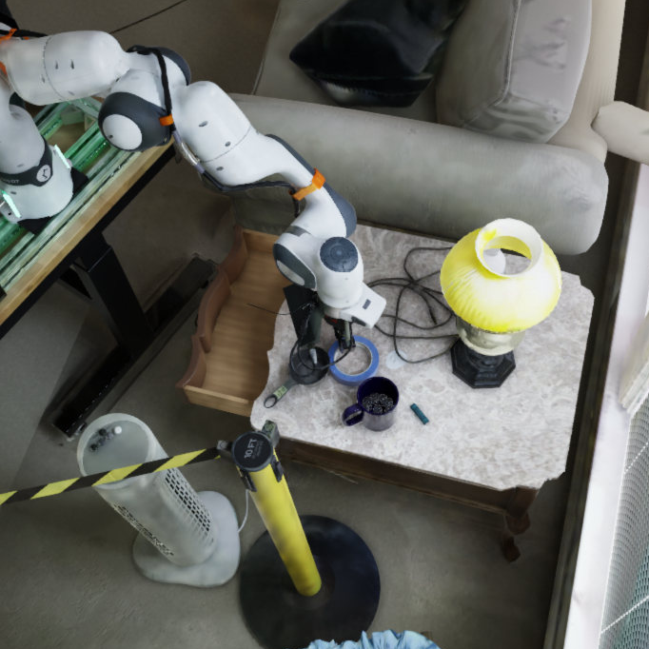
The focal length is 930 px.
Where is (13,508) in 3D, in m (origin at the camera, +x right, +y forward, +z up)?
(-0.819, 2.426, -0.485)

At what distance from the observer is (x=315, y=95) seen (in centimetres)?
237.0

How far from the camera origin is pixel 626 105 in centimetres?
206.7

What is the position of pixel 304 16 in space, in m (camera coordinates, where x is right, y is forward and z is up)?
(-0.055, 2.496, 0.827)

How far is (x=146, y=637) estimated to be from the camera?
2260 mm

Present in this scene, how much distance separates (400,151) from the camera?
6.593 ft

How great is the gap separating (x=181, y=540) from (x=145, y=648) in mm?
381

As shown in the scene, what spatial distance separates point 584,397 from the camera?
97.83 inches

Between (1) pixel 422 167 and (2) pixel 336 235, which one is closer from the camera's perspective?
(2) pixel 336 235

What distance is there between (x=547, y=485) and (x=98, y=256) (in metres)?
1.258

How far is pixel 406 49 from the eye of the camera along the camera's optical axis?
7.151 ft

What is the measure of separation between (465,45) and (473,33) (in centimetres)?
3.0

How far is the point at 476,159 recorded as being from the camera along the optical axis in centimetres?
198.7

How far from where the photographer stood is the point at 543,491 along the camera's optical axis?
7.791 ft

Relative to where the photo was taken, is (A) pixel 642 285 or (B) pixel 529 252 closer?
(B) pixel 529 252

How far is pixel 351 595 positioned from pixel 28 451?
96.0 cm

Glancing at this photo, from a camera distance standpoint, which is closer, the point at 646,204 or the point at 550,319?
the point at 550,319
